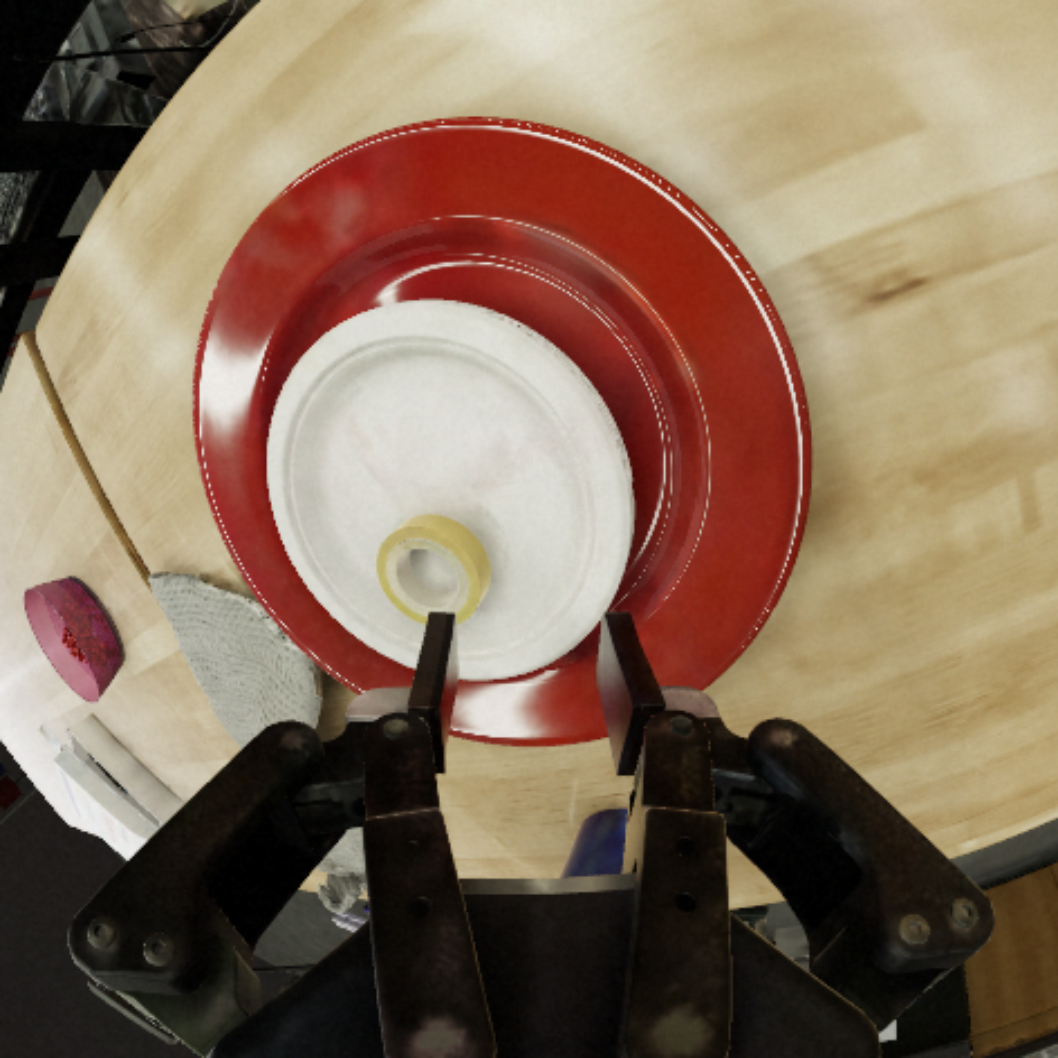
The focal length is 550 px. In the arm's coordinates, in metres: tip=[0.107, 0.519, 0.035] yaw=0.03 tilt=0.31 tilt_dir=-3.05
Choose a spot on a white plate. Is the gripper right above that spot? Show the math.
White plate: pixel (458, 431)
Where the gripper would land: (579, 535)
Gap right in the image ≈ -0.048 m
Gap up in the image ≈ 0.032 m
Image right, in the arm's axes = (cos(yaw), sin(yaw)) = (cos(0.03), sin(0.03)) = (1.000, 0.030)
Image up, in the arm's axes = (-sin(yaw), cos(yaw)) = (-0.030, 1.000)
Move = gap right * image right + gap up * image up = -0.048 * (1.000, 0.030) + 0.032 * (-0.030, 1.000) = (-0.049, 0.031) m
Target = tip + move = (0.107, 0.519) + (-0.049, 0.031) = (0.058, 0.550) m
Distance to move = sqrt((-0.049)^2 + 0.031^2) = 0.058 m
Lined up (within 0.02 m)? 0.058 >= 0.02, so no
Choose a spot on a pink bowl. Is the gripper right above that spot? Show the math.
Pink bowl: pixel (72, 599)
Where the gripper would land: (579, 535)
Gap right in the image ≈ -0.401 m
Gap up in the image ≈ -0.115 m
Image right, in the arm's axes = (cos(yaw), sin(yaw)) = (cos(0.03), sin(0.03)) = (1.000, 0.030)
Image up, in the arm's axes = (-sin(yaw), cos(yaw)) = (-0.030, 1.000)
Move = gap right * image right + gap up * image up = -0.401 * (1.000, 0.030) + (-0.115) * (-0.030, 1.000) = (-0.398, -0.127) m
Target = tip + move = (0.107, 0.519) + (-0.398, -0.127) = (-0.291, 0.392) m
Distance to move = sqrt((-0.398)^2 + (-0.127)^2) = 0.418 m
Lined up (within 0.02 m)? 0.418 >= 0.02, so no
